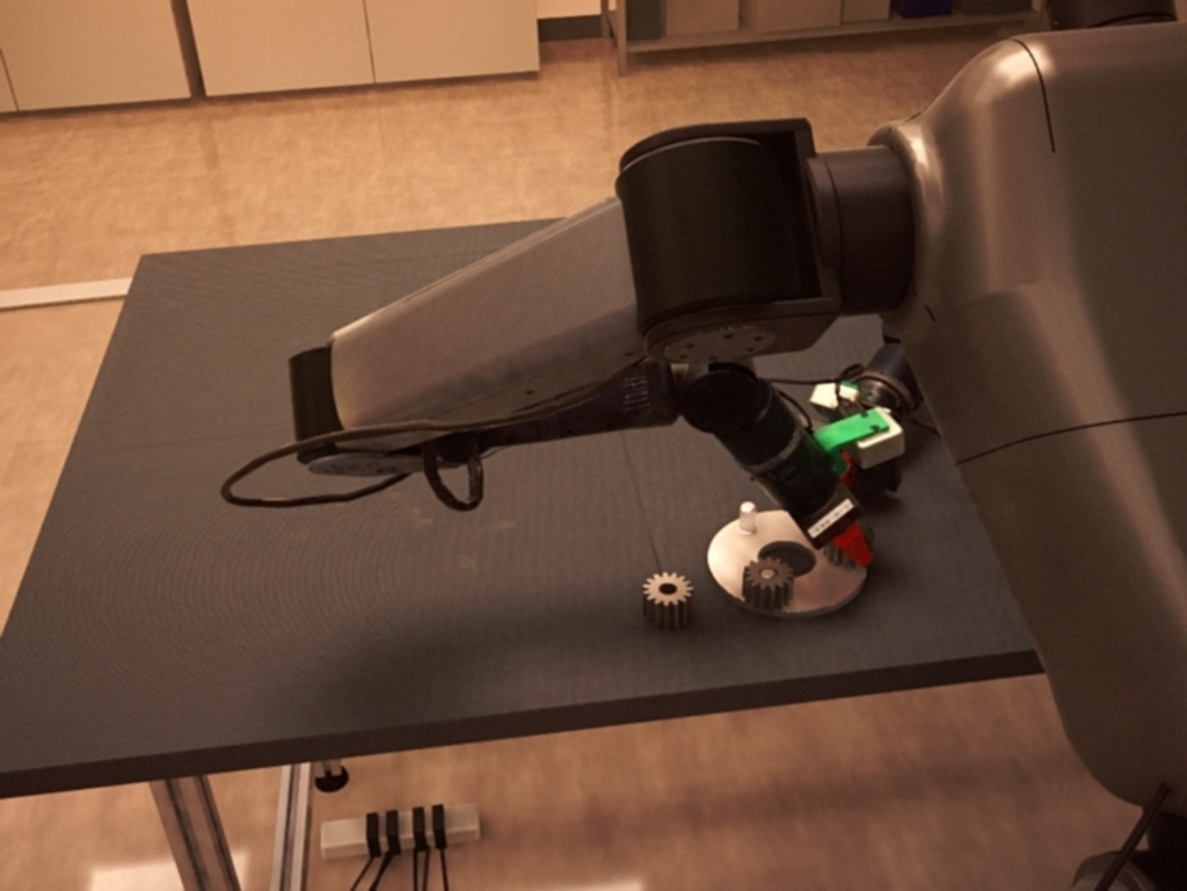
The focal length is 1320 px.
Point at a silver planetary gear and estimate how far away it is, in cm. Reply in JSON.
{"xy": [765, 592], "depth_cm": 108.8}
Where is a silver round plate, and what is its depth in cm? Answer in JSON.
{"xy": [741, 542], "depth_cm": 117.3}
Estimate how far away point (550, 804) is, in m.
2.080
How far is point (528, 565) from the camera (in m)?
1.170
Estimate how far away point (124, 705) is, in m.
1.045
